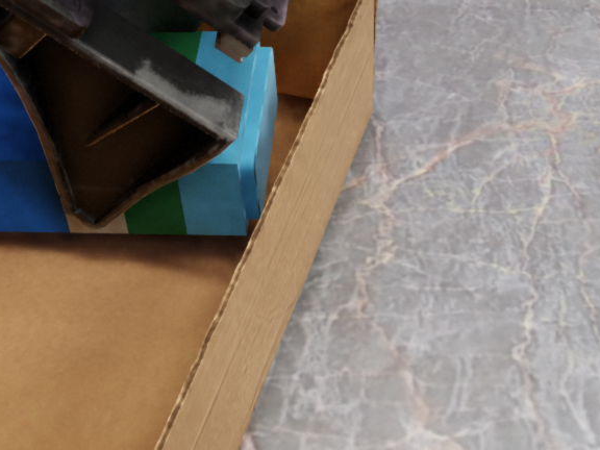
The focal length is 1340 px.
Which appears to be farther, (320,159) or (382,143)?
(382,143)

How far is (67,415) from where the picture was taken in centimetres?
39.7

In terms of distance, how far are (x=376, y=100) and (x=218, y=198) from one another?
0.117 m

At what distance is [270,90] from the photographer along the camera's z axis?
1.459ft

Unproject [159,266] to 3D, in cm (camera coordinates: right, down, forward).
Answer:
(-4.6, 1.4, 44.1)

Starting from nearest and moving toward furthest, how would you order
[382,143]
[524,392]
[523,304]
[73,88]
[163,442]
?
[163,442], [73,88], [524,392], [523,304], [382,143]

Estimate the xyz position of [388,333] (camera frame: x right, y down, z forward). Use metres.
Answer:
(0.028, 0.035, 0.425)

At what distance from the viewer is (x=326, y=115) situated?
0.426m

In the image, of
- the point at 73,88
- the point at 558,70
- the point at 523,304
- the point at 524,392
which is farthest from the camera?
the point at 558,70

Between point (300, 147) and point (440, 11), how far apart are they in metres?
0.180

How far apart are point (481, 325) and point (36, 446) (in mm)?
144

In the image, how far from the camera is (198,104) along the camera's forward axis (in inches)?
14.25

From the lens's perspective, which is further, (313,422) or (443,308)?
(443,308)

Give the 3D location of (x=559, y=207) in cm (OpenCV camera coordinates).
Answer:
(9.2, -0.6, 46.9)

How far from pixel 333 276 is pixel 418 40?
140 millimetres

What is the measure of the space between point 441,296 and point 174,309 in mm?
87

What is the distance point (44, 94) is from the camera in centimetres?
38.3

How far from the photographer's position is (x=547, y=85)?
1.707ft

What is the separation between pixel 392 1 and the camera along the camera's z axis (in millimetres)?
562

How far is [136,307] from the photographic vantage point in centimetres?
42.8

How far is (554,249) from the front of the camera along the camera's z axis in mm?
454

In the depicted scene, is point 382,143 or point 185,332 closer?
point 185,332

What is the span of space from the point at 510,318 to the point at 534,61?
14.1cm
